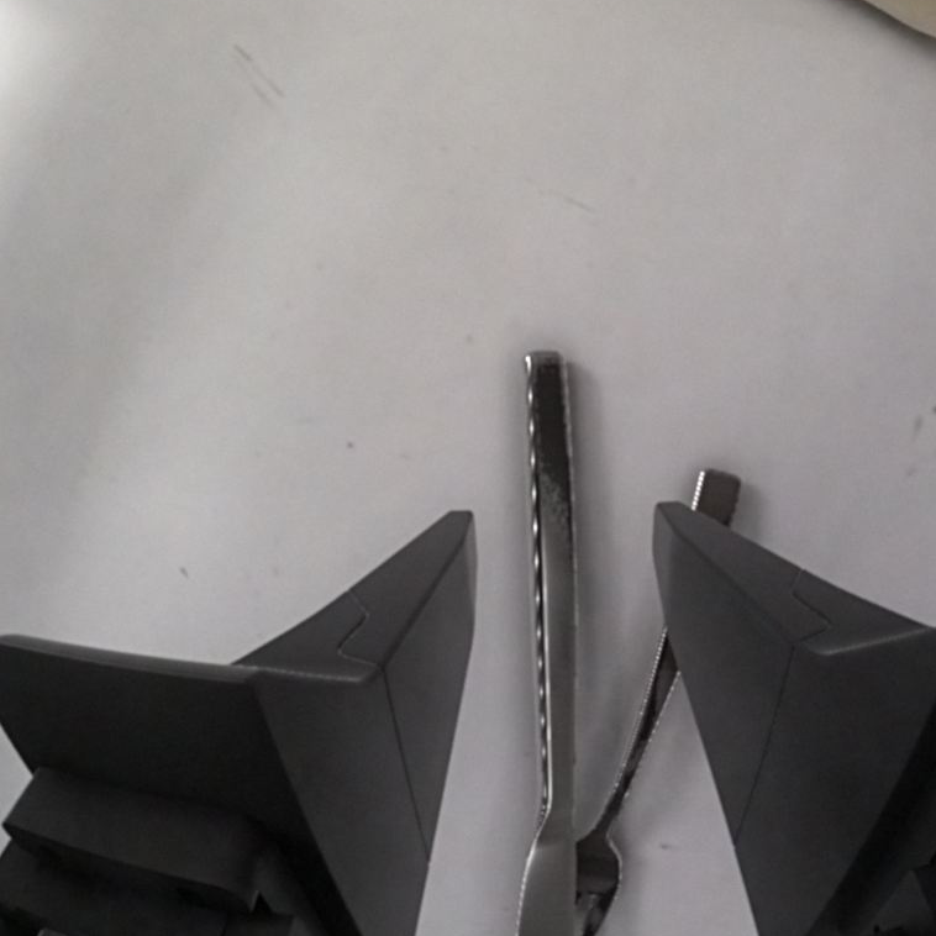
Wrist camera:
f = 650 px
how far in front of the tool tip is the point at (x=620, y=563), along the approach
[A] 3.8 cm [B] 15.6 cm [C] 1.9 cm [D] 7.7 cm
A
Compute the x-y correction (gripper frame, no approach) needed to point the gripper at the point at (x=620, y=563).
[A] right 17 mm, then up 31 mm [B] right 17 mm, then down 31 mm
B
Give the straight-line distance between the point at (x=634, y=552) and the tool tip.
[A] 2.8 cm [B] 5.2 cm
B
